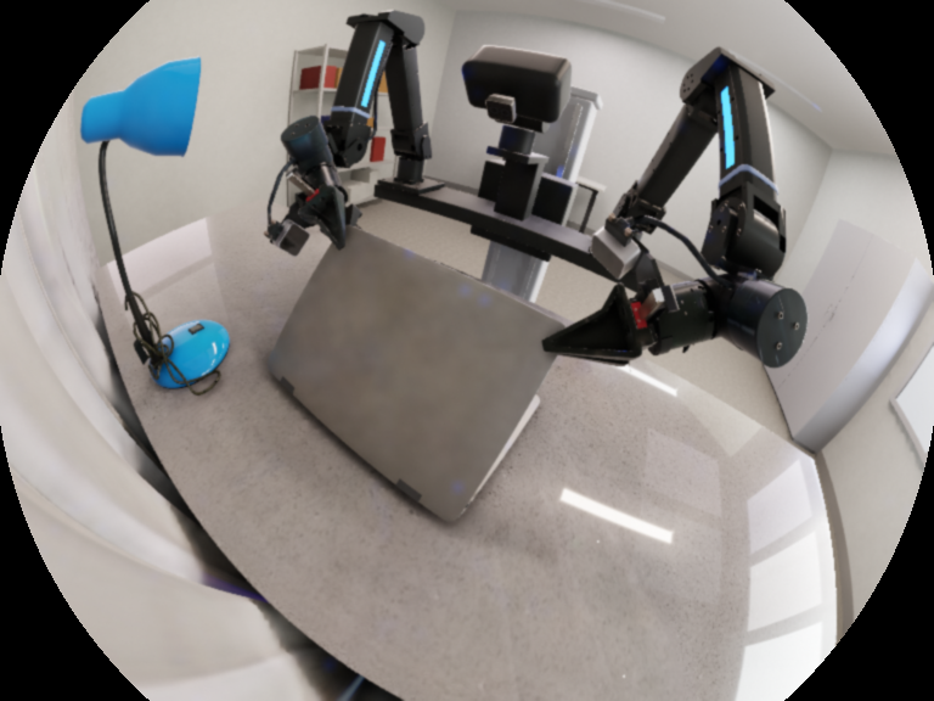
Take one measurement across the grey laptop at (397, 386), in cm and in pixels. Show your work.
Physical size ≈ 21.1 cm
Edge pixels: (359, 454), (462, 273)
Apparent size = √((462 − 359)² + (454 − 273)²) = 208 px
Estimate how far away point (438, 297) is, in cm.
31.6
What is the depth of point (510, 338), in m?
0.288
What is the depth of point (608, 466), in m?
0.368
